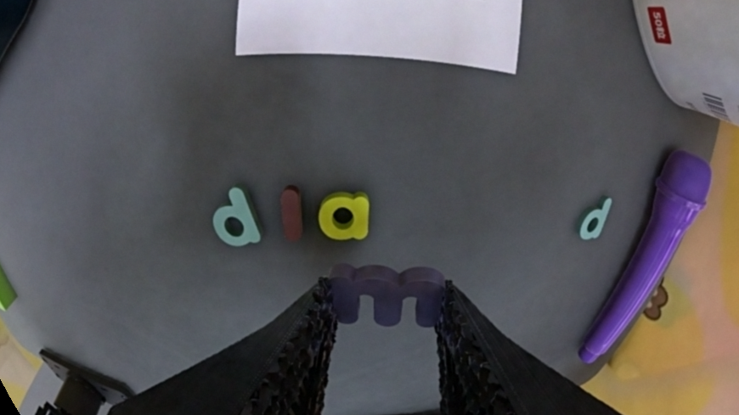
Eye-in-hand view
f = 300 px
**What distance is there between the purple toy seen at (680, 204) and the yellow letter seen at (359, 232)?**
0.23 meters.

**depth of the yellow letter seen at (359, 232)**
0.15 meters.

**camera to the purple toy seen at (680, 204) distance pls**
0.15 meters.

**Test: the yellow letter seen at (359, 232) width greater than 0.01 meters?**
Yes.

